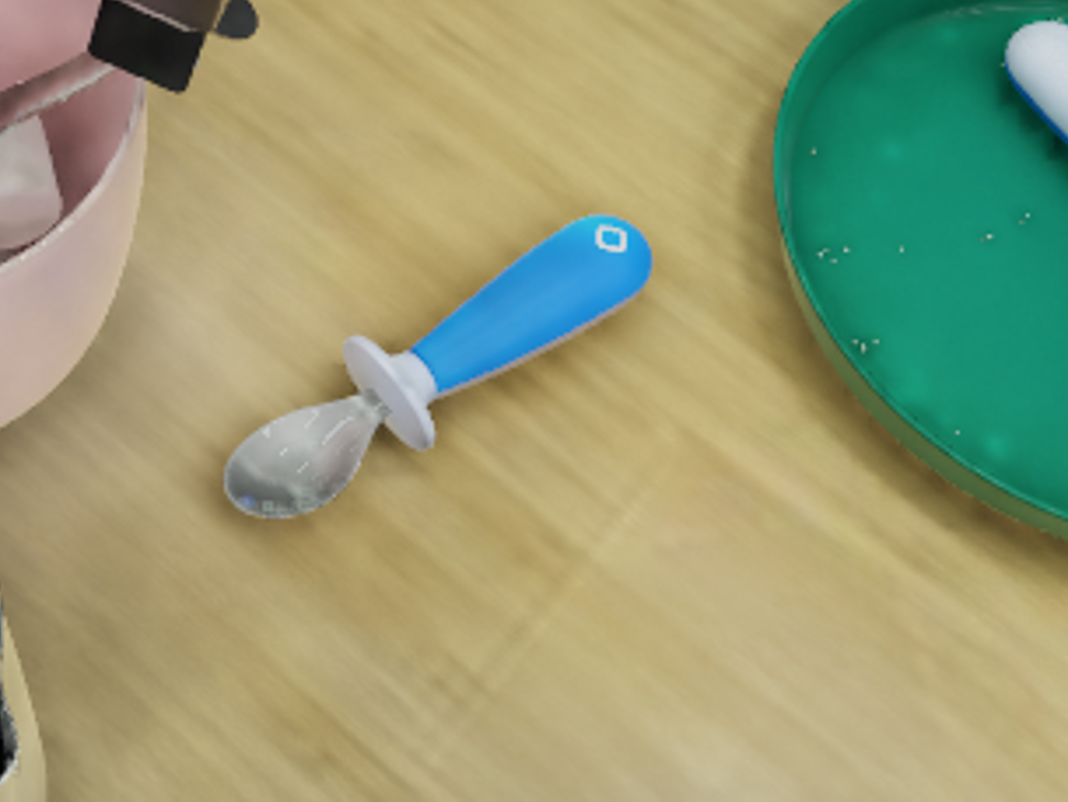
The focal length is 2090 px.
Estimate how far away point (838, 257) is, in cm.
53.9
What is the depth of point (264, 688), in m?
0.464
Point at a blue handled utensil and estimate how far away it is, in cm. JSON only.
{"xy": [541, 306], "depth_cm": 50.6}
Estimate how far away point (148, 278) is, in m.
0.524
